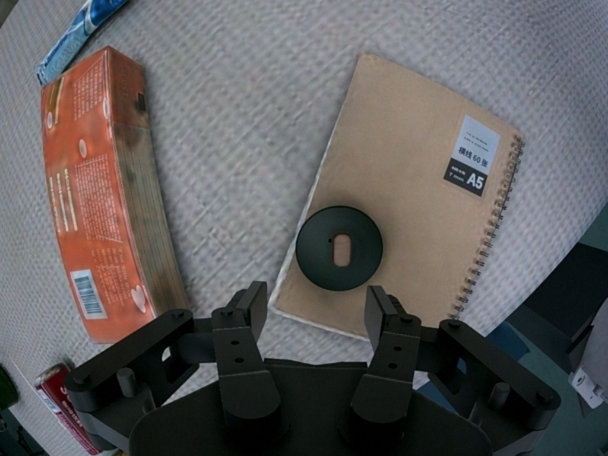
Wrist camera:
Input: Say how the jaws should travel, in their own frame, to arrive at the point at column 134, row 69. Give it in cm. Reply in plain English.
Output: 15.1cm to the left, 16.0cm up and 6.6cm forward from the fingertips.
Input: Advance the TCP 6cm along its approach direction: would it remain short of the orange box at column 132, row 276? (Y/N)
Output: N
Input: Is the orange box left or right of the robot hand? Reply in plain English.
Output: My answer: left.
Input: Determine the axial distance between the fingertips and the point at column 383, row 279. Give it in cm. Reply in plain English.
Output: 7.2cm or so.
Input: Which way should the end effector shift to line up with the point at column 383, row 279, left or right? Reply in plain English.
Output: Right, judging by the image.
Input: How far is it from the fingertips to the point at column 318, row 234 (cm)? Reply in plain English.
Output: Looks like 6.3cm.
